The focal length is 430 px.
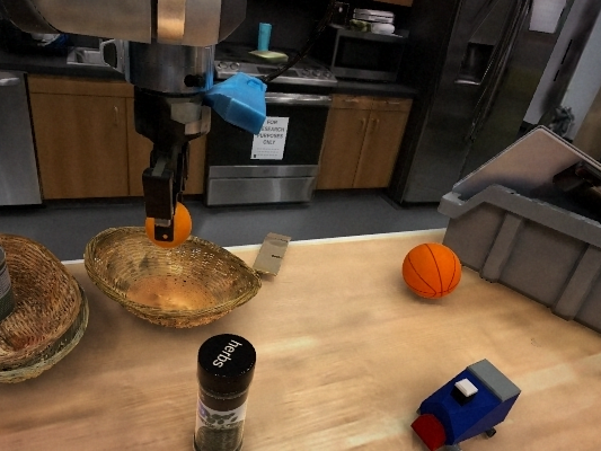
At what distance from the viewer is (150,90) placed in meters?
0.419

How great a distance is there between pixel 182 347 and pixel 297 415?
0.530ft

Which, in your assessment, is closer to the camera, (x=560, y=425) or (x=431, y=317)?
(x=560, y=425)

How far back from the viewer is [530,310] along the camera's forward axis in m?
0.715

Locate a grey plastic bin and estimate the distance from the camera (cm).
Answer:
(590, 255), 64.5 cm

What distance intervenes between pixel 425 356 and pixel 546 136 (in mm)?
346

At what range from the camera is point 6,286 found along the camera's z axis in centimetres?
47.3

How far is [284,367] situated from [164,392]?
142 mm

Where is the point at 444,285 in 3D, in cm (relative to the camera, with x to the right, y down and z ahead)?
(21.4, 9.0, 65.3)

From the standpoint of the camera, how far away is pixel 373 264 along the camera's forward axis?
0.759 metres

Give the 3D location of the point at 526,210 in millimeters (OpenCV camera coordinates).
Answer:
(345, -23, 676)

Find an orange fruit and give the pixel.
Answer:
(182, 233)

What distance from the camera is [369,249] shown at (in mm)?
799

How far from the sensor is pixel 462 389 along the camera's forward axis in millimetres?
447

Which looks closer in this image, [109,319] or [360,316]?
[109,319]

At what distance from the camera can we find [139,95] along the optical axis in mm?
423

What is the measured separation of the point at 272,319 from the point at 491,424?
0.939ft

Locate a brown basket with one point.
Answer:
(157, 297)

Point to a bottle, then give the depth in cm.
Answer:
[218, 408], 36.8 cm

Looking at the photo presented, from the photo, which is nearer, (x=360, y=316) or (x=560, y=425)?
(x=560, y=425)

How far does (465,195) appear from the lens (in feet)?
2.557
